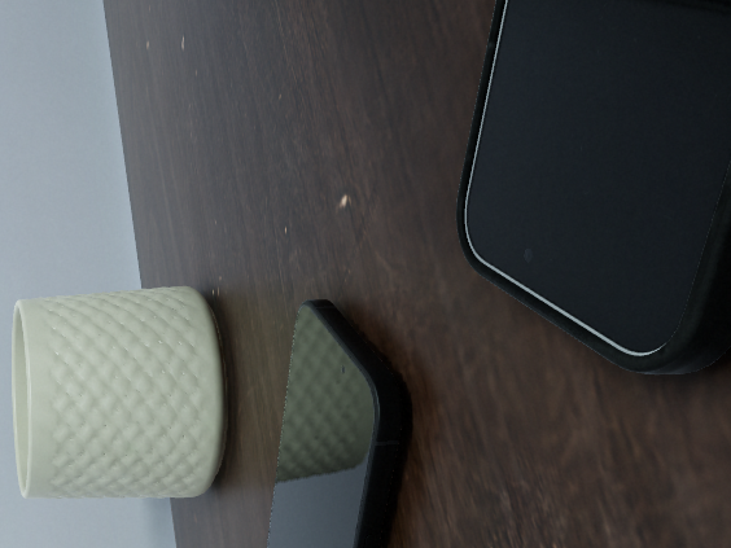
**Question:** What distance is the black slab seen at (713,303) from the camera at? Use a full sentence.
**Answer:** From where the picture was taken, the black slab seen at (713,303) is about 141 mm away.

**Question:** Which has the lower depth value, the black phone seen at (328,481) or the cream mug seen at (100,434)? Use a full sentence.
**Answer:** Looking at the black phone seen at (328,481) and the cream mug seen at (100,434), what sits nearer the lens is the black phone.

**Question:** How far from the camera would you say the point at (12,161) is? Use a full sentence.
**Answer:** The distance between the lens and the point at (12,161) is 645 mm.

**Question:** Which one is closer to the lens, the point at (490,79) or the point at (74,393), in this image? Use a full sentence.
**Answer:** In the depth comparison of the point at (490,79) and the point at (74,393), the closer one is the point at (490,79).

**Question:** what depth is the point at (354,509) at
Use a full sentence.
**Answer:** As far as I can tell, the point at (354,509) is 258 mm from the camera.

